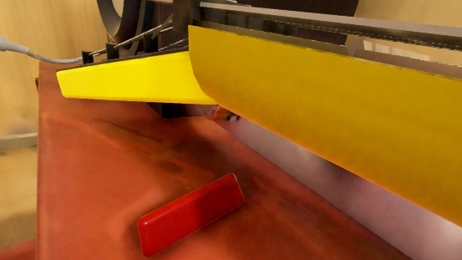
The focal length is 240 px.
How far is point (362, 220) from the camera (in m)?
0.101
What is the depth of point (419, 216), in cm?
8.9
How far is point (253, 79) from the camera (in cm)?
4.1
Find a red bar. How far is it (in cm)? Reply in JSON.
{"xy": [150, 225], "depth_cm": 6.7}
